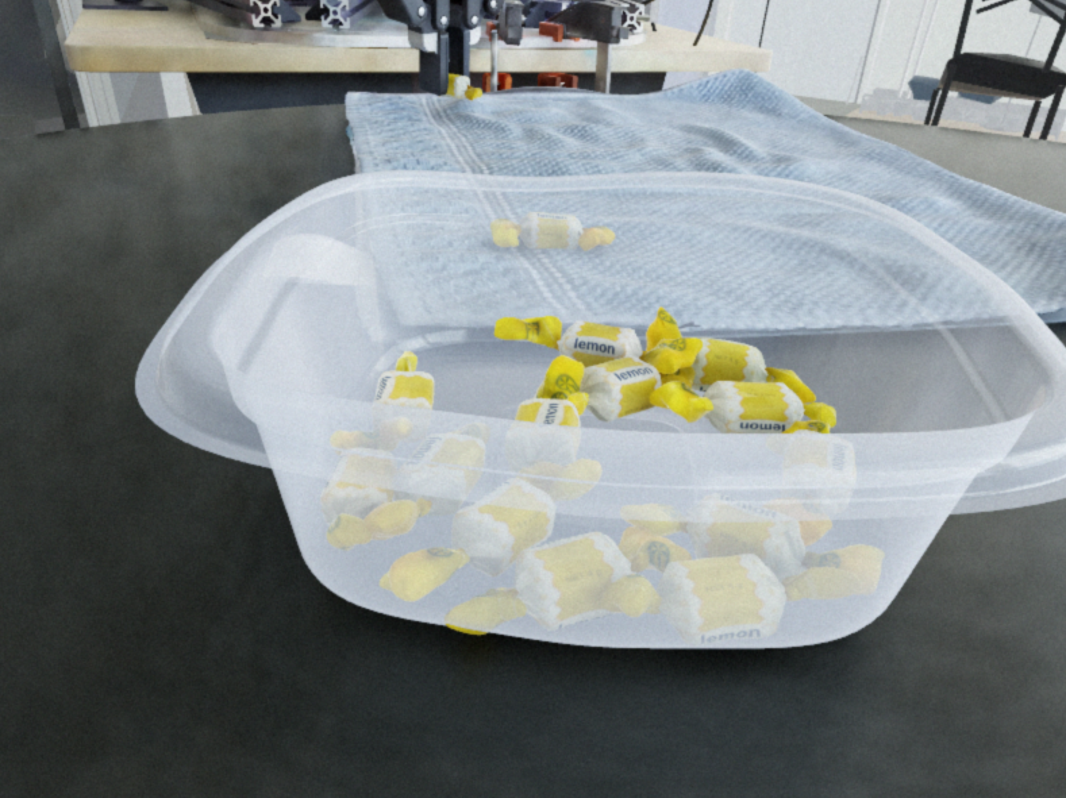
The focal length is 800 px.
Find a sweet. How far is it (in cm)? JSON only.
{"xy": [758, 405], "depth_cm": 21.6}
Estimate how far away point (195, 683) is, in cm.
14.7
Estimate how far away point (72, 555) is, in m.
0.17
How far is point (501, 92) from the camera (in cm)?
61.0
